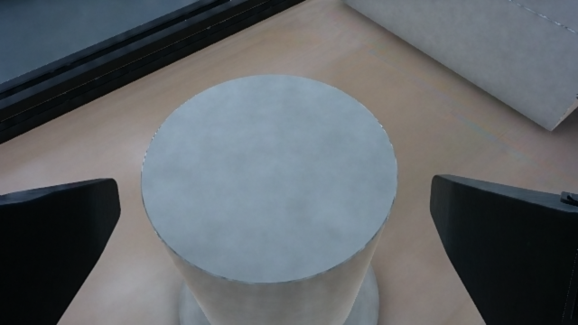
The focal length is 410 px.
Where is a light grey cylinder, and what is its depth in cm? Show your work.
Pixel: (296, 173)
Opposite edges: (142, 199), (394, 199)
Span in the image = 394 - 142 = 252 px
Physical span ≈ 5.4 cm
Depth = focal length × physical span / span in the image = 410 × 5.4 / 252 = 8.8 cm
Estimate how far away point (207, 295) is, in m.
0.093
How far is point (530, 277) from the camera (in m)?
0.067
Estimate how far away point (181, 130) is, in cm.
9.8
